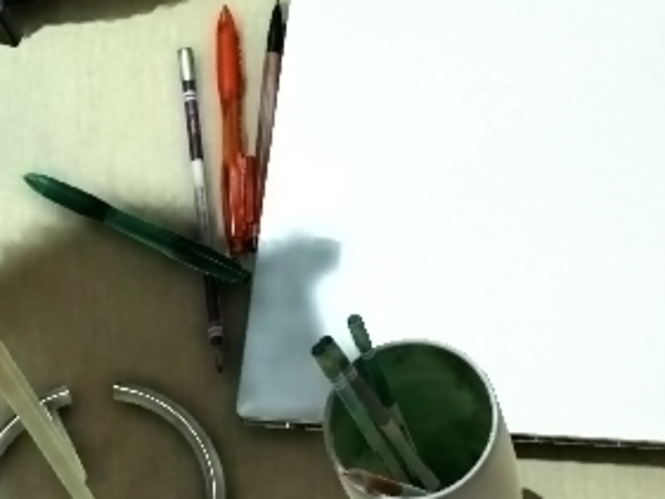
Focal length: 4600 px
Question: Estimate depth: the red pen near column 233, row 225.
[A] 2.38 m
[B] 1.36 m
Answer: A

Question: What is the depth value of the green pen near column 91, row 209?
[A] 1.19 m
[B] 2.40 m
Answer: B

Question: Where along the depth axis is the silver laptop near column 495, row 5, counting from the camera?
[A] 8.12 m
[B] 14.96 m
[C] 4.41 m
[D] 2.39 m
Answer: D

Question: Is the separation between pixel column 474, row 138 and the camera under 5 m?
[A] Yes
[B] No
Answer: A

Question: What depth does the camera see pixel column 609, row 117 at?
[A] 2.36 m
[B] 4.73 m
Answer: A

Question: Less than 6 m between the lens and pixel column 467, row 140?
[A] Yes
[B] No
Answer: A

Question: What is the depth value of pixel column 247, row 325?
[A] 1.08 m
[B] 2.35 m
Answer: B

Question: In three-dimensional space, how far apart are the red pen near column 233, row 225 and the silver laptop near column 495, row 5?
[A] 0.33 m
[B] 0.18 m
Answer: B

